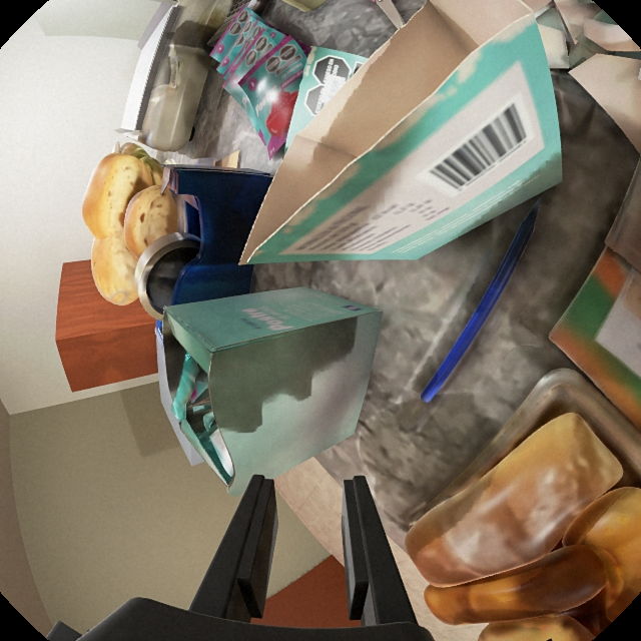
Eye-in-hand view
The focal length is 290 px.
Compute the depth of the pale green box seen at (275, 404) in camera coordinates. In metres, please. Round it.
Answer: 0.14 metres
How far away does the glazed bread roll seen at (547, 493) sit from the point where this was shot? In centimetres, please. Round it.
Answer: 9 centimetres
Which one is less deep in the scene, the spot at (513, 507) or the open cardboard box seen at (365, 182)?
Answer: the open cardboard box seen at (365, 182)
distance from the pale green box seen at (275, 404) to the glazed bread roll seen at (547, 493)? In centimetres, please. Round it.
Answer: 14 centimetres
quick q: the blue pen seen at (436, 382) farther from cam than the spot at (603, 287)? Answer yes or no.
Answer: yes
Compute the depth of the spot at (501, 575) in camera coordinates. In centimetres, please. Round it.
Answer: 10 centimetres
